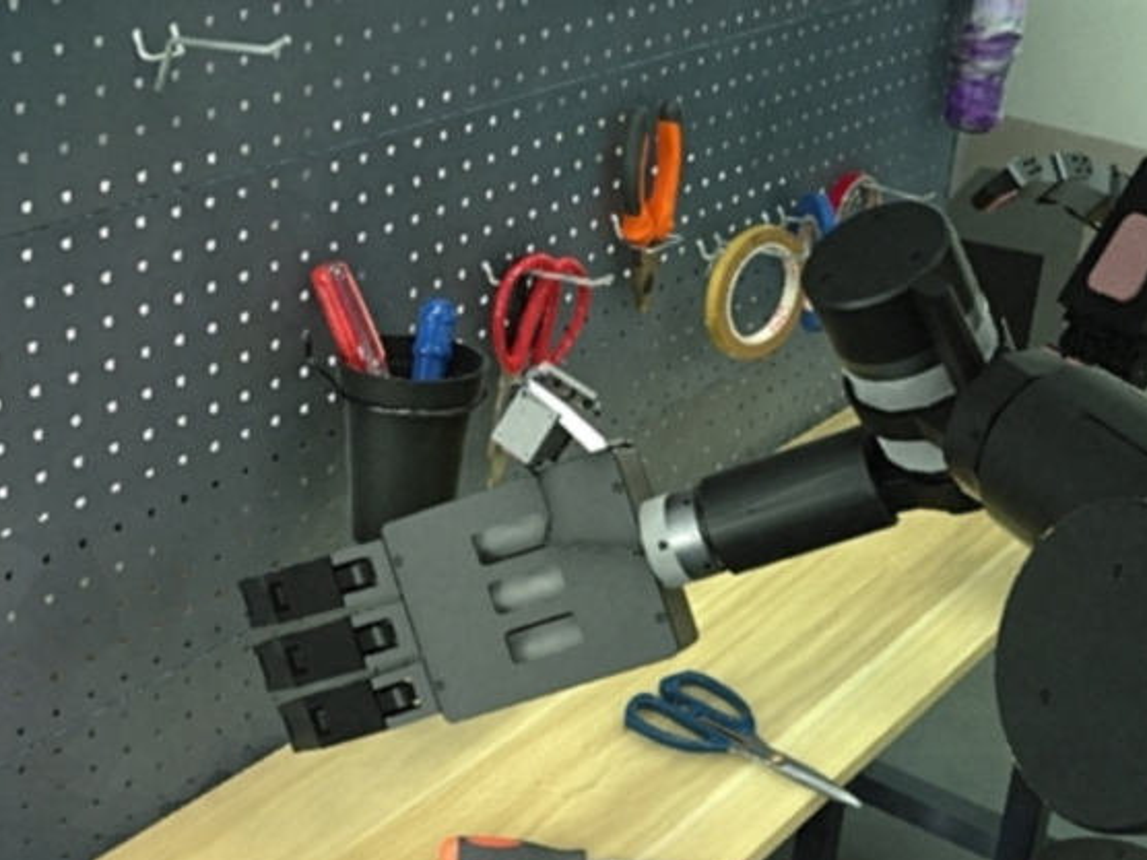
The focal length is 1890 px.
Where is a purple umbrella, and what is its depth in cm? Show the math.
Pixel: (995, 21)
Opposite edges: (951, 60), (1010, 69)
Span in the image = sqrt((1010 - 951)^2 + (69 - 60)^2) = 60 px
True span ≈ 5.5 cm
Distance from the camera = focal length * true span / span in the image = 1890 * 5.5 / 60 = 173.2 cm
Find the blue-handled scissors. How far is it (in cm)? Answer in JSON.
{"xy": [747, 722], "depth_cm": 130.7}
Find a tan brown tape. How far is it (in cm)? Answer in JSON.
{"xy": [718, 335], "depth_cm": 147.9}
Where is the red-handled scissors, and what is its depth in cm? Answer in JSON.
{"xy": [527, 328], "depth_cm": 128.2}
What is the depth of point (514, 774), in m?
1.245
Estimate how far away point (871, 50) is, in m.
1.643
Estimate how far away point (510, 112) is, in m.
1.241
